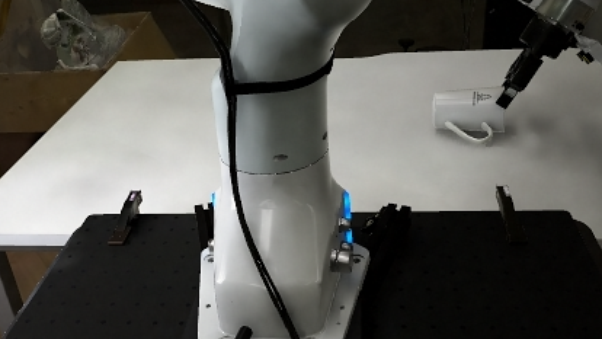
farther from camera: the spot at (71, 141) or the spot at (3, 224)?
The spot at (71, 141).
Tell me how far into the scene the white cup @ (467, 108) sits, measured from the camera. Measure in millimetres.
About 1184 mm.
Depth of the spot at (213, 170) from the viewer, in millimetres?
About 1154 mm.
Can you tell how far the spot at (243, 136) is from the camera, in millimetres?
About 590 mm.
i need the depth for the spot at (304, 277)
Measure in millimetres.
About 588 mm.
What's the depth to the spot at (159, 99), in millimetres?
About 1464 mm.
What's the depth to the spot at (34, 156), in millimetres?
About 1251 mm.
